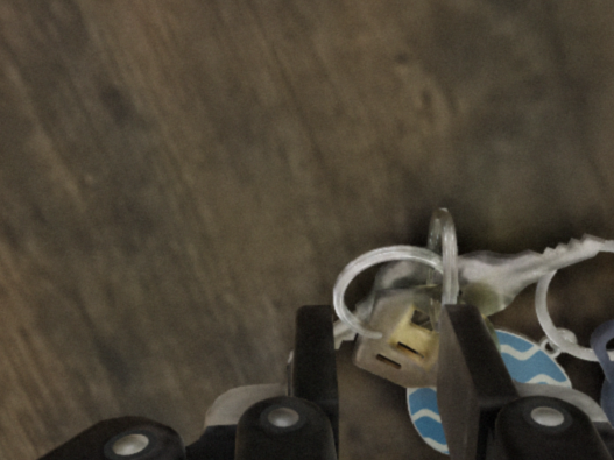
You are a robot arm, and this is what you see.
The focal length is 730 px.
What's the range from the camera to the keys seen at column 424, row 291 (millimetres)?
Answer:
Approximately 176 mm
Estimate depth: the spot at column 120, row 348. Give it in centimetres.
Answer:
Approximately 19.8 cm
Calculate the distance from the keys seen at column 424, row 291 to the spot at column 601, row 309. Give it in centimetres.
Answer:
Approximately 4.5 cm
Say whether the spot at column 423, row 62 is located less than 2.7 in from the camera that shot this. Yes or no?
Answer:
No
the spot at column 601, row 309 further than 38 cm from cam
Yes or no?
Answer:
No
